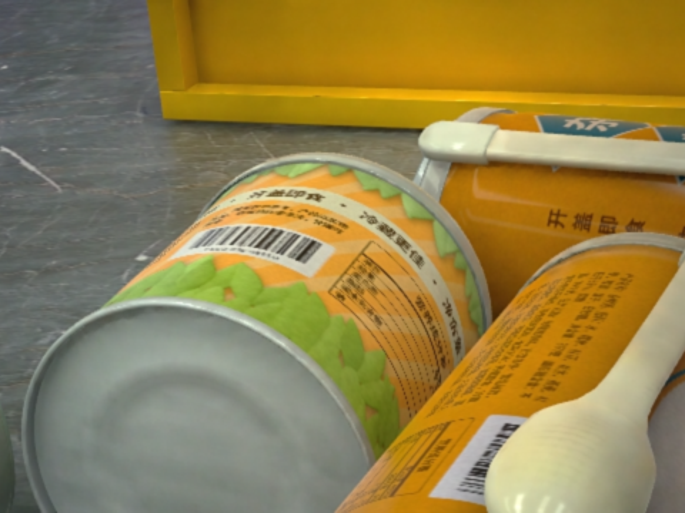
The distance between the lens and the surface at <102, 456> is 35.4cm.
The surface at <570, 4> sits 62.6cm from the camera.
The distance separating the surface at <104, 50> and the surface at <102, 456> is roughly 48.6cm.
